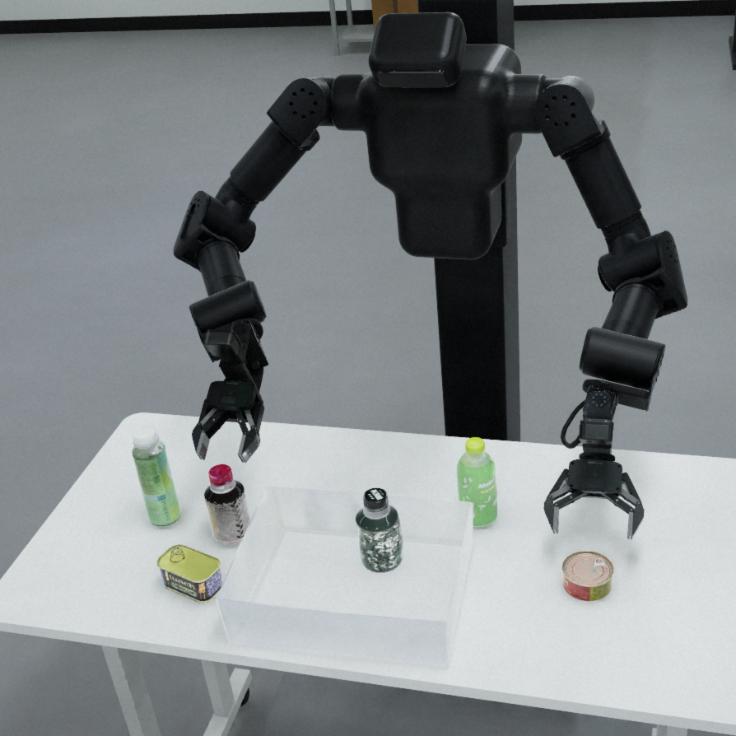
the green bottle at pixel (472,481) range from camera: 1.65 metres
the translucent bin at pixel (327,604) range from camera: 1.58 metres
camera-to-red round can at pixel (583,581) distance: 1.53 metres
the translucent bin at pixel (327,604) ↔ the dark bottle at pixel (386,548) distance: 0.12 metres
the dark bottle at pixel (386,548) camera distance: 1.59 metres
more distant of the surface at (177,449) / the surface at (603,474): The surface at (177,449)
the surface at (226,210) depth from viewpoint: 2.00 metres
